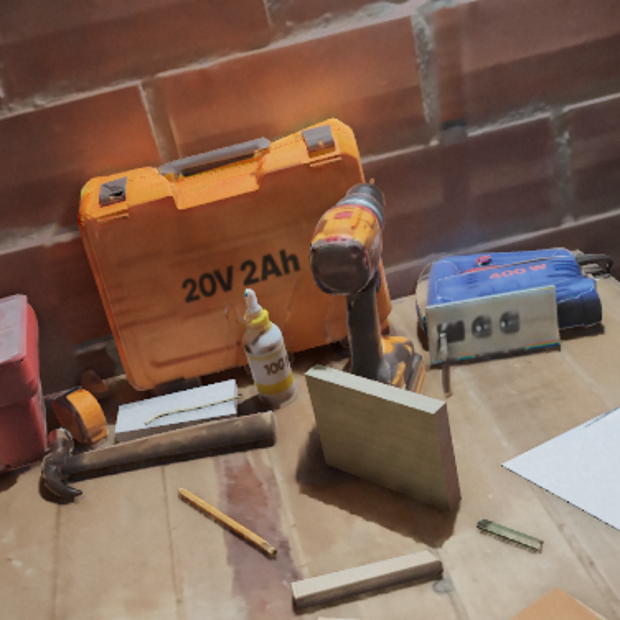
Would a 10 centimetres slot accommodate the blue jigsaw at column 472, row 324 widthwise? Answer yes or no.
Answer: No
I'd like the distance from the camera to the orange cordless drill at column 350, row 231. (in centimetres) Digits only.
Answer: 90.3
